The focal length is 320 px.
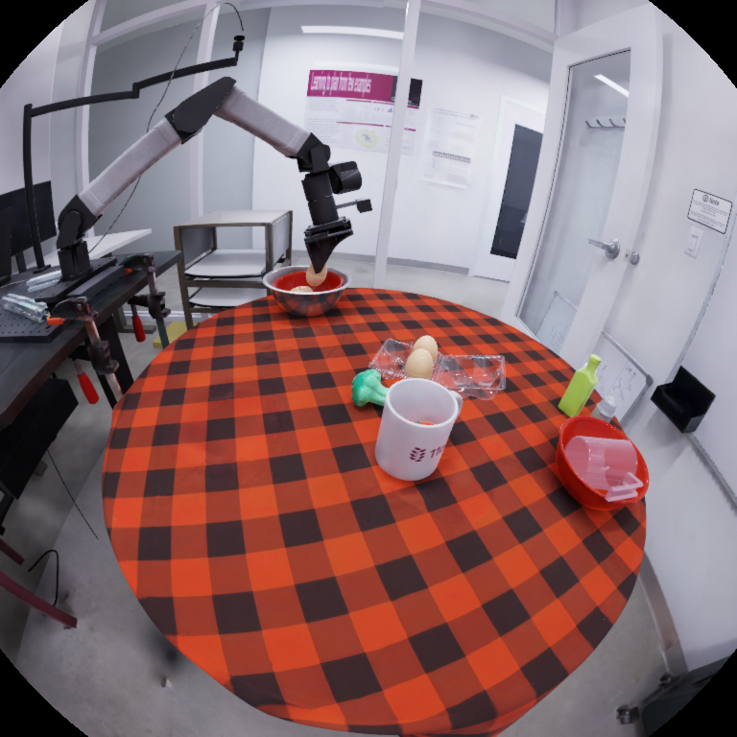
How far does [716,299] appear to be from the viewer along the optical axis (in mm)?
616

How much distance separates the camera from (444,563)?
0.912 feet

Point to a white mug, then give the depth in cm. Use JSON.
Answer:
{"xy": [396, 451], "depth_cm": 34.0}

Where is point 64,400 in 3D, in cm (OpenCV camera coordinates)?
(-103.2, 10.9, 73.1)

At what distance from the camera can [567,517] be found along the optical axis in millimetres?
323

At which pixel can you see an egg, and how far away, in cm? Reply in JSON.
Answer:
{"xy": [419, 357], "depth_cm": 48.2}

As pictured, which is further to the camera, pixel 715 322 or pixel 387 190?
pixel 387 190

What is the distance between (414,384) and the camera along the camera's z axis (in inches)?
14.82

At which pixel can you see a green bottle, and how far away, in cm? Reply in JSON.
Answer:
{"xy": [572, 397], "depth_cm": 47.9}

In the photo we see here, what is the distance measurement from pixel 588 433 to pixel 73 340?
0.79m

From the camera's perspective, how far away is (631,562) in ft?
0.84

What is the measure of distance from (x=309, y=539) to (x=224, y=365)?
345 millimetres

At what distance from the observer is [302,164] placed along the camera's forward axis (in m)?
0.56

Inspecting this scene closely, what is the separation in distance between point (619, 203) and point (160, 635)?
7.503ft

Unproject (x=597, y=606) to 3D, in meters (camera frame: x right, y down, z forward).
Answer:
(0.254, 0.265, 0.217)

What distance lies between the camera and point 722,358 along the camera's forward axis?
0.60 metres

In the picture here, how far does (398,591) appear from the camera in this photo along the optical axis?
0.25m

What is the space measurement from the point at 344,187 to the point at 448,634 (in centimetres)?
73.5

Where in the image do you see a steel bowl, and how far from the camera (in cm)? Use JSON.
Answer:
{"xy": [300, 307], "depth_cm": 64.4}

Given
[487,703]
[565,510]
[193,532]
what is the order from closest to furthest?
[487,703] → [193,532] → [565,510]
